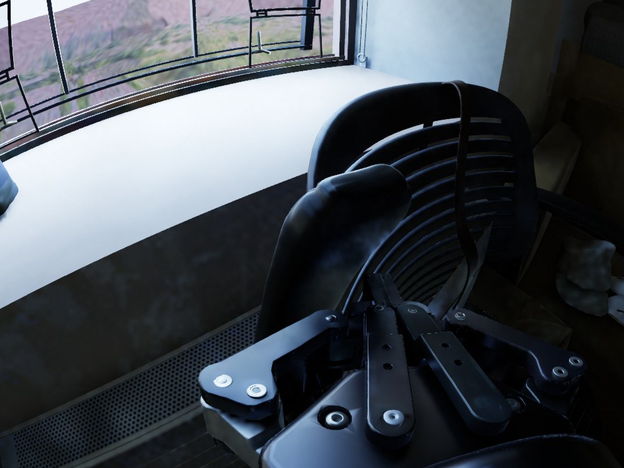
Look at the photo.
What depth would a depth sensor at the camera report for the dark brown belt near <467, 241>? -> 418 millimetres
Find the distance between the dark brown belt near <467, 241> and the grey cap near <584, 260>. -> 496 millimetres
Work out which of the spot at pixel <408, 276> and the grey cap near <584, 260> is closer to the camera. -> the spot at pixel <408, 276>
